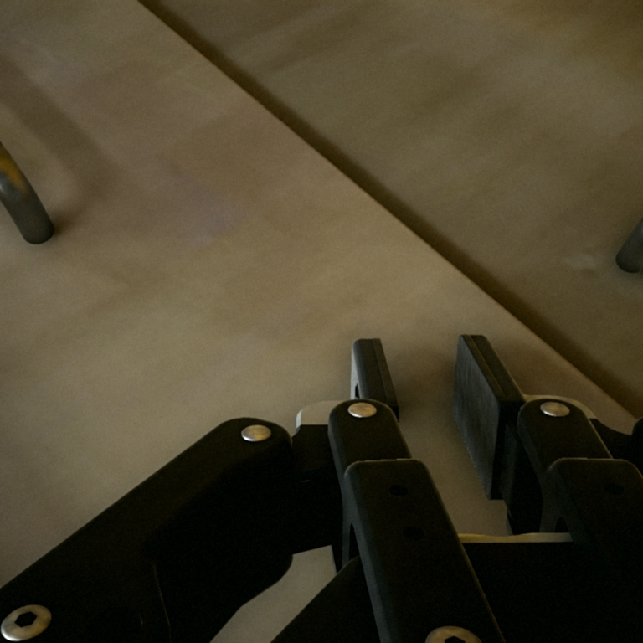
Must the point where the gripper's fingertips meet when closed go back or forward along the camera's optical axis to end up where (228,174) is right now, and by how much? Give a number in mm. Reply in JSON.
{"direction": "forward", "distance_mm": 38}

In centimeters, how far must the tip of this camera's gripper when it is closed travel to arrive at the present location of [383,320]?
2.1

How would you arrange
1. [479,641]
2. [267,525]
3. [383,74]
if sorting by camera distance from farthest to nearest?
[383,74], [267,525], [479,641]

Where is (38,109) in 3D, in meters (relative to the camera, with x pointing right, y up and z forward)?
(-0.088, 0.066, 0.222)

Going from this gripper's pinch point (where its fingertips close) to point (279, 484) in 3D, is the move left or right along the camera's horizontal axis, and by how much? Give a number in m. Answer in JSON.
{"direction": "left", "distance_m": 0.030}

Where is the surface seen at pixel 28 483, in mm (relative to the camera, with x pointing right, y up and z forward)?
(-68, -37, 165)

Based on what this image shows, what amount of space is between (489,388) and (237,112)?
5.01 inches

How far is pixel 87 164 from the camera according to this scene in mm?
212

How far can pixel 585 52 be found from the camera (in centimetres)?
26.6

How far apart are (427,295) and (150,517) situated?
0.111 m

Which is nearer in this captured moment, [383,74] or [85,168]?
[85,168]

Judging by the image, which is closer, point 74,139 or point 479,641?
point 479,641

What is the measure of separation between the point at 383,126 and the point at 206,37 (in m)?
0.078

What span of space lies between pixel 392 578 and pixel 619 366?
0.480 ft

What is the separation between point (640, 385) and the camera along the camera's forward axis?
0.658ft

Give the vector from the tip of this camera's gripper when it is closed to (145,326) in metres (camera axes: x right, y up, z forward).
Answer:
(-0.069, 0.011, 0.014)

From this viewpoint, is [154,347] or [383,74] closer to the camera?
[154,347]

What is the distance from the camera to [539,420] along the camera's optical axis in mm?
122

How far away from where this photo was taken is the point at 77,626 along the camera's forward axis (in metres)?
0.080

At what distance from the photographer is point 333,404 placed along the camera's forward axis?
5.54 inches

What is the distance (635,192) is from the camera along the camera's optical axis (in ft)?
0.767

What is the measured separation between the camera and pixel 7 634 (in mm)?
78

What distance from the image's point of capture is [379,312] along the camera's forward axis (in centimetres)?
18.8

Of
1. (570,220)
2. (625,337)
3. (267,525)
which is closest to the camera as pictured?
(267,525)

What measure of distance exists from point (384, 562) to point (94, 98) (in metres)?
0.190

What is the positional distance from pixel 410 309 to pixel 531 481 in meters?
0.071

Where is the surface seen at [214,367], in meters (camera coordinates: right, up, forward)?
(-0.027, -0.012, 0.180)
